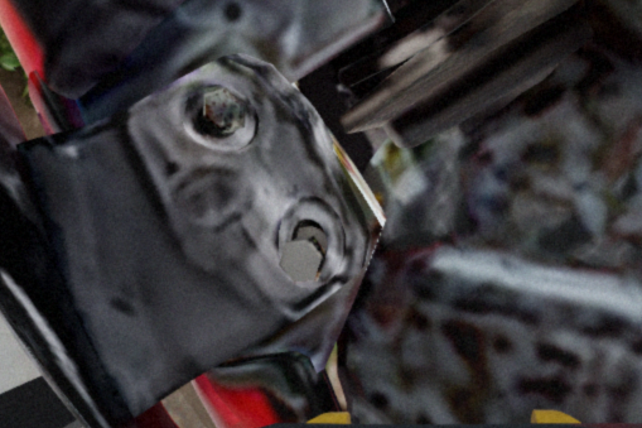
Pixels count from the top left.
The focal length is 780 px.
does the gripper's pointing line pass within 4 centimetres of the spot at column 415, row 405
(yes/no)
No.
Report the distance the spot at column 201, row 240 lies ahead of the fingertips along the gripper's heading. Measure in cm.
6.6 centimetres.
Estimate the straight-line distance from the gripper tips to the bolt at column 312, row 256. Measure in cm.
7.1 centimetres.
